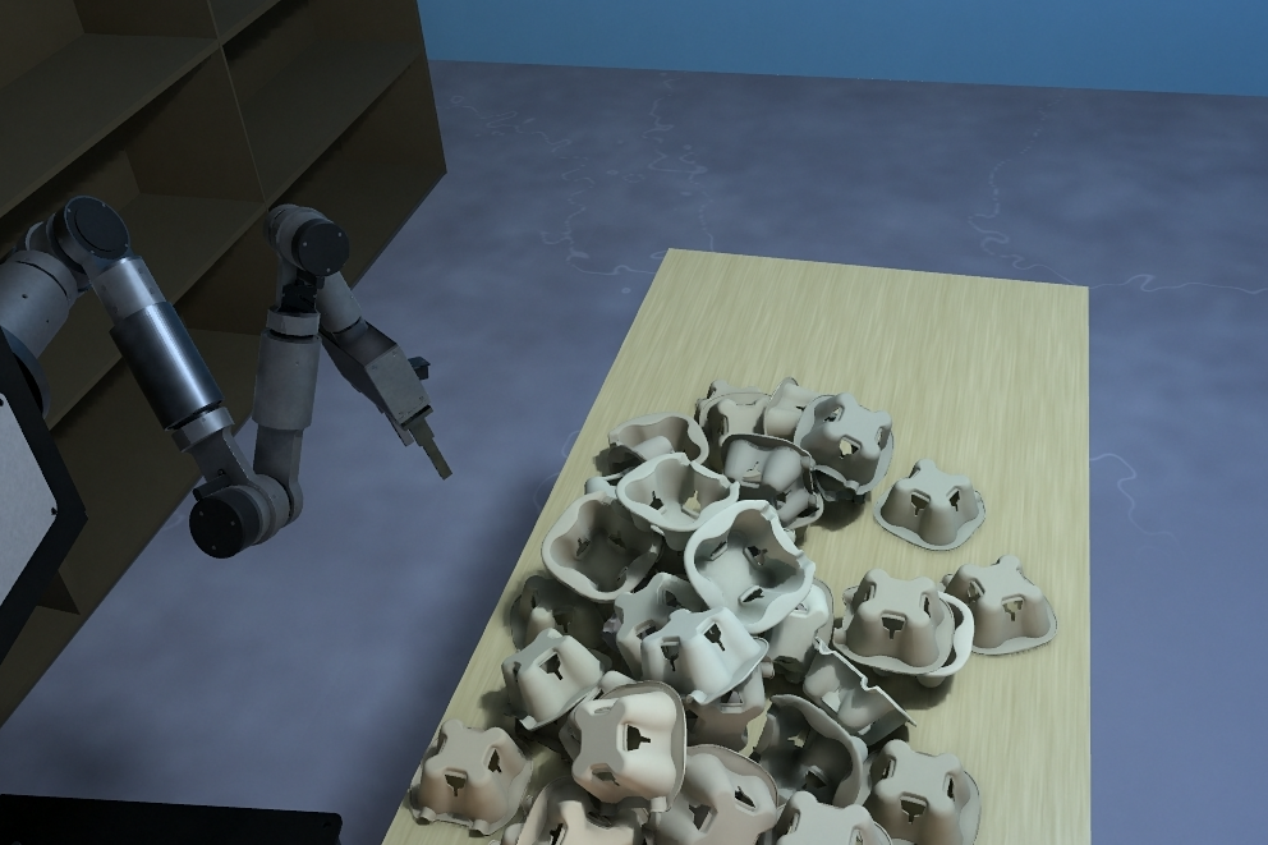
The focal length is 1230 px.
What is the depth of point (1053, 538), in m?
1.313
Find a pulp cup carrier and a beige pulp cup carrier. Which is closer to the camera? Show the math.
Pulp cup carrier: pixel (863, 425), depth ≈ 130.5 cm
Beige pulp cup carrier: pixel (468, 753), depth ≈ 111.6 cm
Comparison: 111.6 < 130.5
Closer: beige pulp cup carrier
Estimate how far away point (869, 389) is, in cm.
154.0
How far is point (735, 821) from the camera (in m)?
0.987
